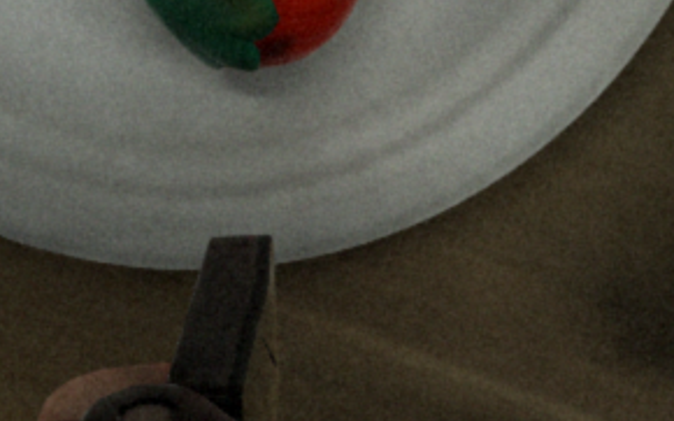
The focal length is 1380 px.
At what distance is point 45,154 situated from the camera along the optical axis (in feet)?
0.946

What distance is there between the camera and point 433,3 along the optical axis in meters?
0.292

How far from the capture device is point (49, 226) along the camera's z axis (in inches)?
11.28

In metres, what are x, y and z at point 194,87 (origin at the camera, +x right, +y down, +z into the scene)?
(-0.030, -0.026, 0.297)

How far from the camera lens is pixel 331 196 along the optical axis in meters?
0.286

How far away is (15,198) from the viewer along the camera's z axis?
0.285m

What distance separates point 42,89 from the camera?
0.296 meters

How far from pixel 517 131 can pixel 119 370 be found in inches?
6.40

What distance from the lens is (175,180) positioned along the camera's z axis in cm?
29.0

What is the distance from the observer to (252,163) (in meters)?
0.291

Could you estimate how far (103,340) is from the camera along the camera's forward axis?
317mm

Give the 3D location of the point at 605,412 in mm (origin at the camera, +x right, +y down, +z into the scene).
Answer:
(64, 48, 324)

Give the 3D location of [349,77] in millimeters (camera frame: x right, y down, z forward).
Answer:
(3, -28, 296)
